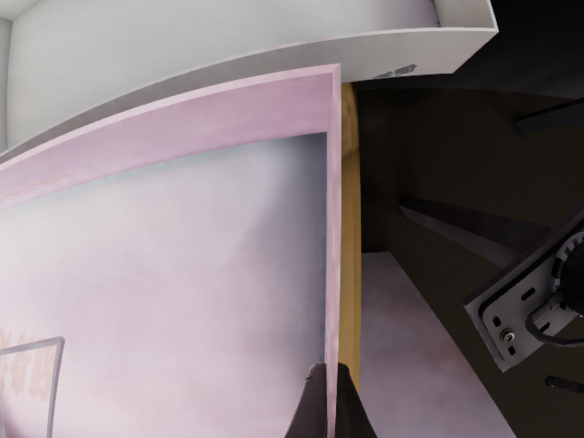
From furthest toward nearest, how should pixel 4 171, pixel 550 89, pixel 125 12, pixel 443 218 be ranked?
pixel 550 89
pixel 443 218
pixel 125 12
pixel 4 171

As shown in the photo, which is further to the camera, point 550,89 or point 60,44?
point 550,89

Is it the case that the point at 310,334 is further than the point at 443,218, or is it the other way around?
the point at 443,218

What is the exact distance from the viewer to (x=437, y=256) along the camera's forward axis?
0.96 metres

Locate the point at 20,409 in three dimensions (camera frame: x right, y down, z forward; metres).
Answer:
(-0.188, 0.122, 0.156)

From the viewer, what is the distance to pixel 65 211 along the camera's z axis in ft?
0.44

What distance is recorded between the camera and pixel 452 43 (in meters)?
0.12

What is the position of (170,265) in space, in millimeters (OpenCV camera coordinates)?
(-49, 18, 132)

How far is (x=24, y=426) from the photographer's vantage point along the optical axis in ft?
0.52

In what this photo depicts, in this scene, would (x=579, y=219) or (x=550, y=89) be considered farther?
(x=550, y=89)

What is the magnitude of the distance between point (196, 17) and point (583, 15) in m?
0.58

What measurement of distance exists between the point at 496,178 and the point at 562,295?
83.6cm

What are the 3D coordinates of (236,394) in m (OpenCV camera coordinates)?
(-0.025, 0.077, 0.137)

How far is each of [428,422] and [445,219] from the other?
0.38 metres

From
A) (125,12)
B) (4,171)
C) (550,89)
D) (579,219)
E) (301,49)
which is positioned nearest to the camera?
(4,171)

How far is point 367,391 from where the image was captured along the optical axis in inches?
12.39

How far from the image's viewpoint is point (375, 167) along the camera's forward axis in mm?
962

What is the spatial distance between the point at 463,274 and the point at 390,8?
966 millimetres

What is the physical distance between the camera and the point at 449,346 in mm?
379

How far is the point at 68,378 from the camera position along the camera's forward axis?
0.15 metres

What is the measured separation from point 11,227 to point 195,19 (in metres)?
0.16

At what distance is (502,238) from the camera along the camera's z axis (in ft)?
1.10

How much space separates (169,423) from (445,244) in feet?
3.18
